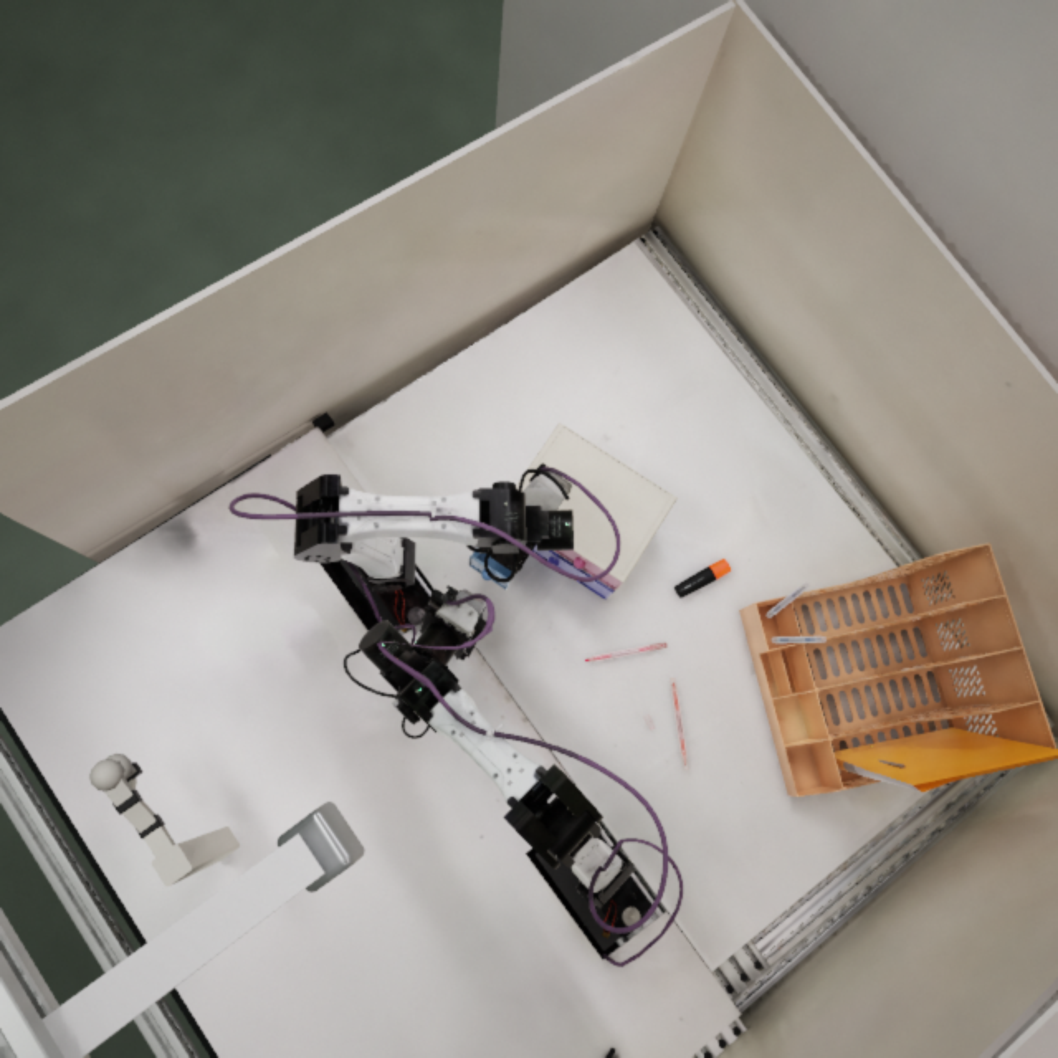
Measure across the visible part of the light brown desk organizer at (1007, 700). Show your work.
Actual size ≈ 40.8 cm
Opposite edges: (765, 712), (1023, 644)
Size in the image = √((1023 − 765)² + (712 − 644)²) = 267 px
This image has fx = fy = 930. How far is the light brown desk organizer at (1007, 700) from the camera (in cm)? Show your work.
Distance from the camera = focal length × actual size ÷ size in the image = 930 × 40.8 ÷ 267 = 142.1 cm
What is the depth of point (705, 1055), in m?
1.49
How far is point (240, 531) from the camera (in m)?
1.61
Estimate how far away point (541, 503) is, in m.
1.38
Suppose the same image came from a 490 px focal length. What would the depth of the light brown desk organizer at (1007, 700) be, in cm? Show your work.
Distance from the camera = focal length × actual size ÷ size in the image = 490 × 40.8 ÷ 267 = 74.9 cm
